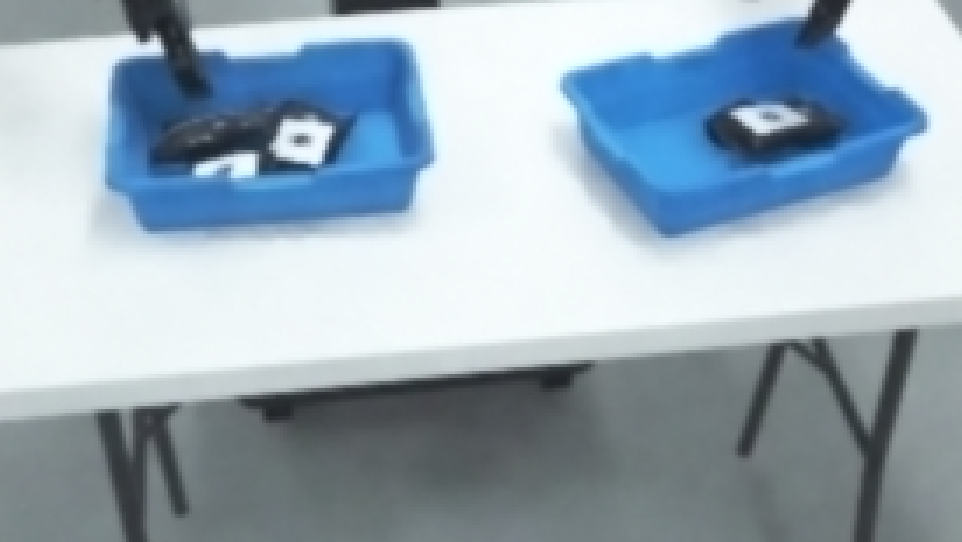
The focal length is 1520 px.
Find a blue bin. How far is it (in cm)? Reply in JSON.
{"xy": [638, 141], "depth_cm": 162.6}
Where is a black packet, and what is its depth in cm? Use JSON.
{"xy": [176, 141], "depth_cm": 158.0}
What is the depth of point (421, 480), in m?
2.32
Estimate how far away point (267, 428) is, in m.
2.40
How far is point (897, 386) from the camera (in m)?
1.70
